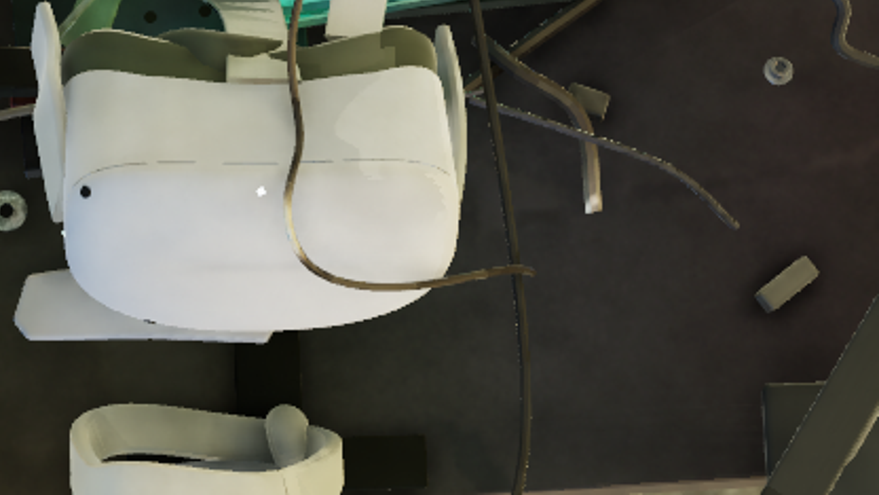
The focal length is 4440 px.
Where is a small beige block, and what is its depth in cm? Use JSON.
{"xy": [791, 286], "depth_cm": 201.9}
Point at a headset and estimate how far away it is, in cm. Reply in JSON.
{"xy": [134, 127], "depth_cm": 181.7}
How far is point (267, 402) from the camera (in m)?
2.009
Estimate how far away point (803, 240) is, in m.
2.038
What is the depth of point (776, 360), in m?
2.020
